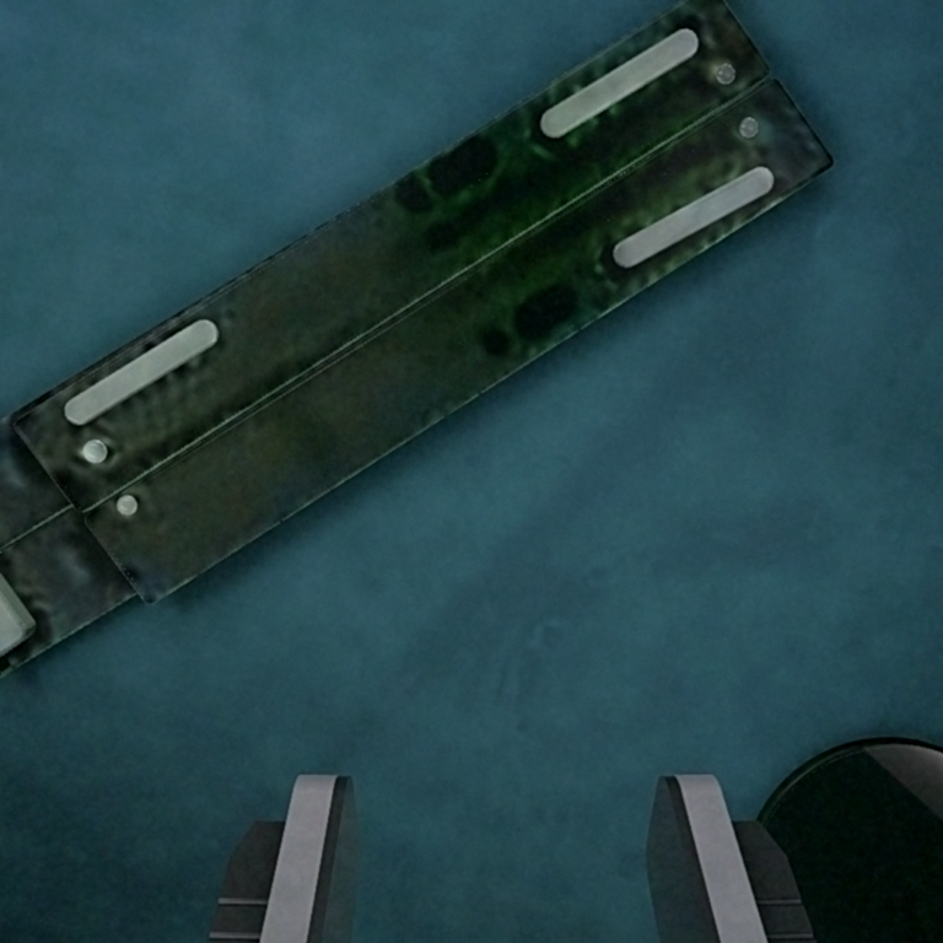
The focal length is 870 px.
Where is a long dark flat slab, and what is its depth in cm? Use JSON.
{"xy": [410, 343], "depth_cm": 23.2}
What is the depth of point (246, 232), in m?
0.242
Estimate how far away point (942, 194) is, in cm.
24.8
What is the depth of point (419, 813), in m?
0.263
